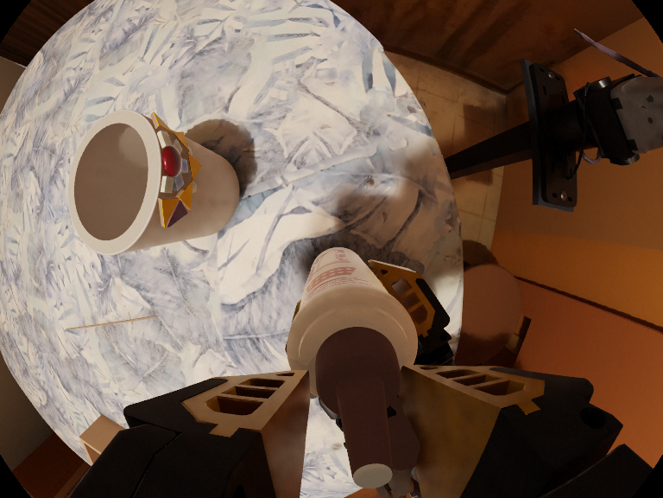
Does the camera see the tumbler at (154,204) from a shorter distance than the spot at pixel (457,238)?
Yes.

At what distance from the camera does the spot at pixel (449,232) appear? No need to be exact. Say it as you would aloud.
Twenty-eight centimetres.

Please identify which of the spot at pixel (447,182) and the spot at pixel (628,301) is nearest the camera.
The spot at pixel (447,182).

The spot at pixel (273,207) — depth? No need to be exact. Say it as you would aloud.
Twenty-eight centimetres.

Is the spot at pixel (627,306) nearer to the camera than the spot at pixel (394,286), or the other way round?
The spot at pixel (394,286).

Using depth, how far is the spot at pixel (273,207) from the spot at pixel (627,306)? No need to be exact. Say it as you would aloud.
Seventy-nine centimetres.

